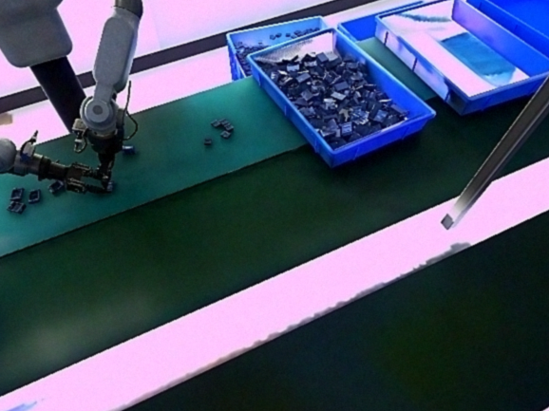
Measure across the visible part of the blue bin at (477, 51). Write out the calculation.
True size ~ 60.0 cm
Opposite edges: (393, 10), (519, 96)
Size in pixels = sqrt((519 - 393)**2 + (96 - 10)**2) = 153 px
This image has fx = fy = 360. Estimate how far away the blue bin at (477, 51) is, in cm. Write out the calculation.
Depth = focal length * true size / size in pixels = 360 * 60.0 / 153 = 141.2 cm
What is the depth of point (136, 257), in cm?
102.9
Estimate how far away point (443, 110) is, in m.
1.28
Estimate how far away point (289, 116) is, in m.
1.27
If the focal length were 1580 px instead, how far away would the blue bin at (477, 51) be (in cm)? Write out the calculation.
Depth = focal length * true size / size in pixels = 1580 * 60.0 / 153 = 619.6 cm
